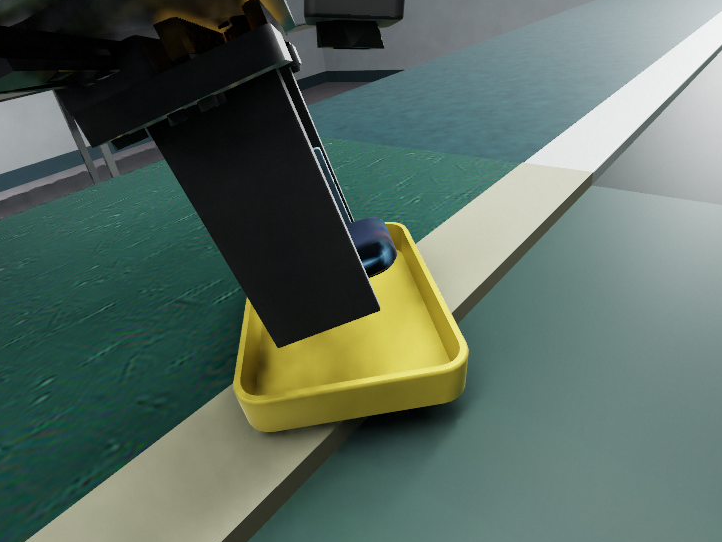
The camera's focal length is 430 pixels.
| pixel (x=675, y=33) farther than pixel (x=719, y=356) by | 16.7 inches |
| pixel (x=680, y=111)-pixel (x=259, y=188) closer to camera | pixel (x=259, y=188) |
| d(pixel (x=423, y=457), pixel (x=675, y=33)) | 27.4 inches |
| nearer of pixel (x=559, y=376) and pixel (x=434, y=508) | pixel (x=434, y=508) |
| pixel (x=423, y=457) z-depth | 5.2 inches |
